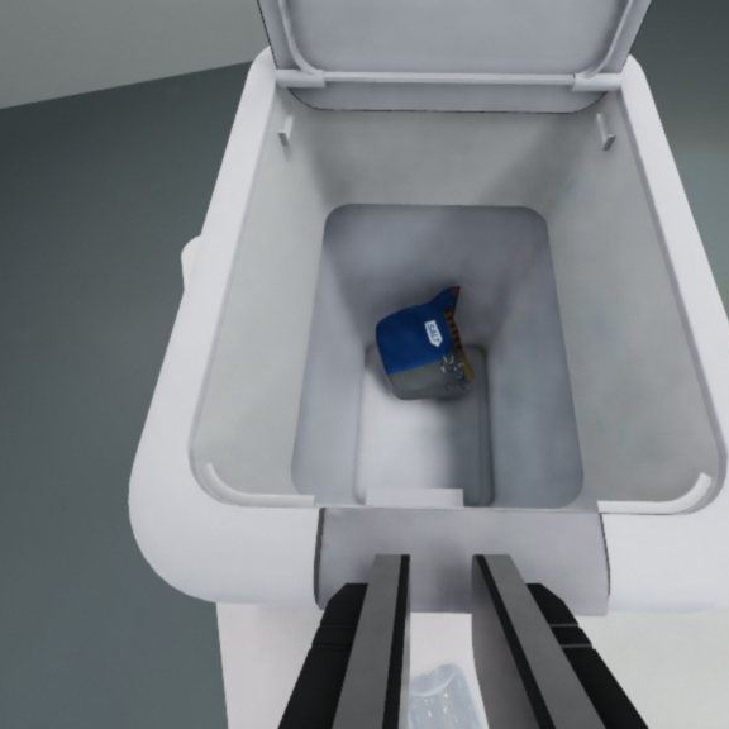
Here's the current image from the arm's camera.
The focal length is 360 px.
[request] Determine if the end effector, advanced 60 cm along its pointing direction, would still be short of the packet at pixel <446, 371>. True or false?
[reply] false
[request] Determine if the end effector, advanced 7.3 cm along its pointing direction, would still be short of the spot at pixel <561, 84>. True or false?
[reply] true
[request] Determine if the end effector, advanced 20 cm along its pointing direction, would still be short of the spot at pixel <375, 462>. True or false?
[reply] true
[request] In the wrist cam, what up/down offset separates the end effector's pointing axis from the packet? (in cm) Round it. Number only. Count down as positive.
[reply] -4
[request] Does aligning the hand with the packet involve moving right? True or false?
[reply] true
[request] Which side would I find the spot at pixel <561, 84> on relative to my fingers, left or right?
[reply] right
[request] To center the gripper on the spot at pixel <375, 462>, go left or right?
[reply] left
